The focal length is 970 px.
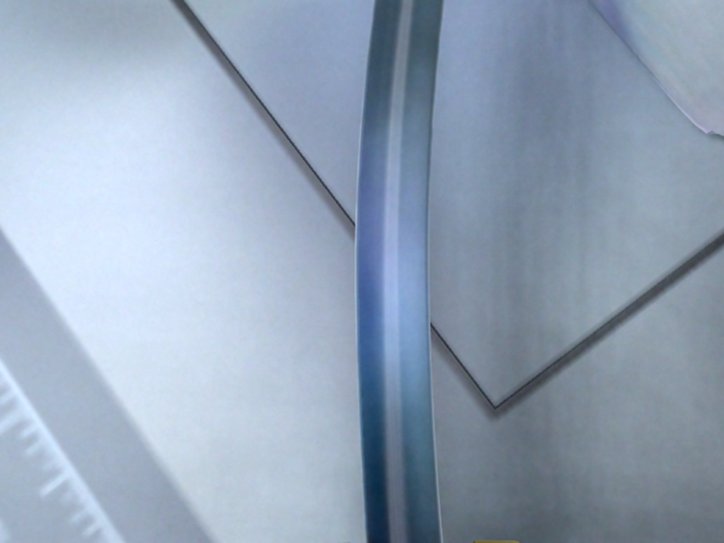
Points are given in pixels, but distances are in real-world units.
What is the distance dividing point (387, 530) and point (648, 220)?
0.082 meters

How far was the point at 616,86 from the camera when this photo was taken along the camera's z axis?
157 millimetres

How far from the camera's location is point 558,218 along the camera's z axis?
0.509 ft

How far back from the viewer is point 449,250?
15.5 centimetres

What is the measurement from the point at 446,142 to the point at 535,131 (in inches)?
0.57

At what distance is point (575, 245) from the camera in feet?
0.506

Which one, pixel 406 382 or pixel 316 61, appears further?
pixel 316 61

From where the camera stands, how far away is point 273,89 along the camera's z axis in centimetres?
16.1

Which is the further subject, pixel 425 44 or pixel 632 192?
pixel 632 192

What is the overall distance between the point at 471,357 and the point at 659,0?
6.0cm

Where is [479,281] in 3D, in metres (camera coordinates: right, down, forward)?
(0.019, 0.002, 0.155)

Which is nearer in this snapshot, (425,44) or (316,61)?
(425,44)

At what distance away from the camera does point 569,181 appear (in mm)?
156

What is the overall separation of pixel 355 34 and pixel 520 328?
56 mm

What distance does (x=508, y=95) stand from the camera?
158 mm

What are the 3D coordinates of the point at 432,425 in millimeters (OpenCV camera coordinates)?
(7, 15, 97)

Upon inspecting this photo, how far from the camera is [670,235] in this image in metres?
0.154
